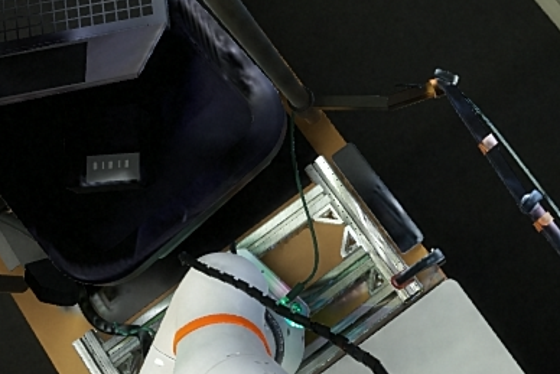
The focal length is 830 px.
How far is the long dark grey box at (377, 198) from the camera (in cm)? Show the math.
Physical size ≈ 20.1 cm
Edges: (340, 148), (414, 247)
Size in pixels = √((414 − 340)² + (247 − 148)²) = 124 px
Depth = focal length × physical size ÷ size in pixels = 830 × 20.1 ÷ 124 = 134.5 cm
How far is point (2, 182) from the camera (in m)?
1.196
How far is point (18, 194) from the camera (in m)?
1.191
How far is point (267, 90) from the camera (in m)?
1.223
